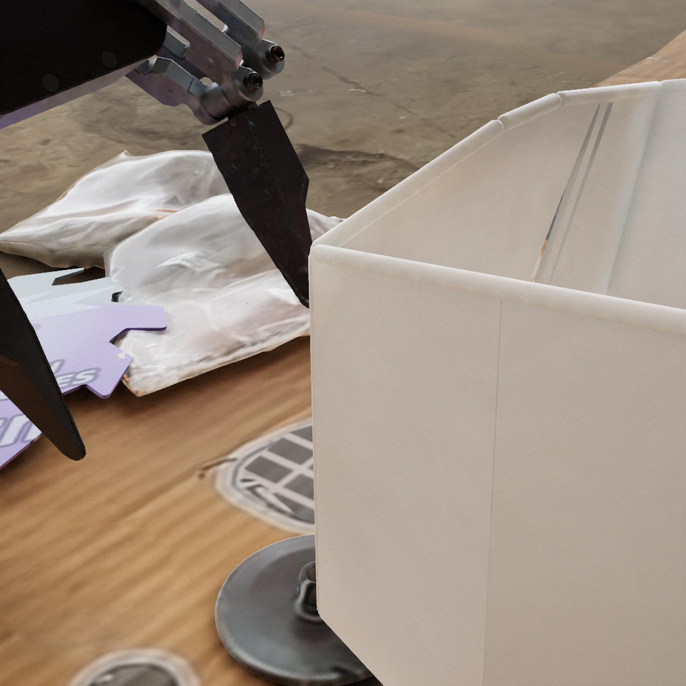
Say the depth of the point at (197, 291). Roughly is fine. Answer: 51 cm
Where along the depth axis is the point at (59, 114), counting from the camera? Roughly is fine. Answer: 80 cm
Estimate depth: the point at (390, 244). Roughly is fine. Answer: 26 cm
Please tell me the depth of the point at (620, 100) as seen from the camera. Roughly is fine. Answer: 32 cm
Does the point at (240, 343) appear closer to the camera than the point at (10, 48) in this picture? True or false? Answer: False
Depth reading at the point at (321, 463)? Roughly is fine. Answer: 27 cm
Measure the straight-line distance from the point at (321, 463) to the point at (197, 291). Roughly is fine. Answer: 25 cm
